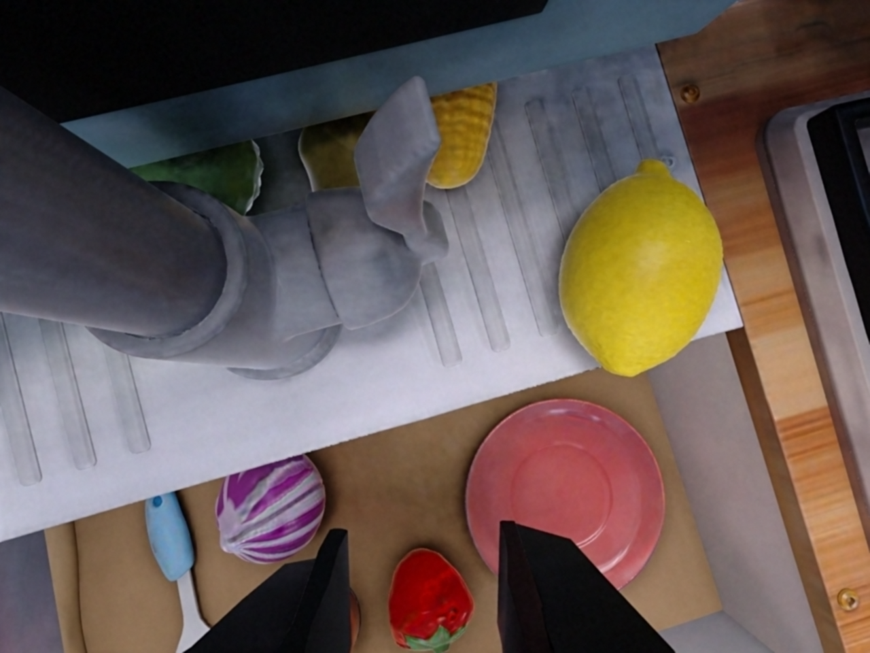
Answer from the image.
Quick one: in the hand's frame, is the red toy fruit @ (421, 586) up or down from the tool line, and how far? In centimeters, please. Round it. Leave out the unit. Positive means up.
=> -9
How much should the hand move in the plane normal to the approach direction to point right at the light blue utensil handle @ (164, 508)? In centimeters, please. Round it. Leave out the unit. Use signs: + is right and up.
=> [-14, -7]
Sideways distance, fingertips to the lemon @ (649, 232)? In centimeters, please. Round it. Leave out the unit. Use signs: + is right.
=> 6
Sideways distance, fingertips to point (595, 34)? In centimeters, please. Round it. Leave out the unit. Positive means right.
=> 4
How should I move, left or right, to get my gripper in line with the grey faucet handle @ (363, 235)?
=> left
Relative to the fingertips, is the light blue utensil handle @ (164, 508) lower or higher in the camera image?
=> higher
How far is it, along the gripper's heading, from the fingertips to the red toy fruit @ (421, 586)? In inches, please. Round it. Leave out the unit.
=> 4
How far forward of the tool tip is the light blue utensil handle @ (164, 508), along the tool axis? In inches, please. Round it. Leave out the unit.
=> 6
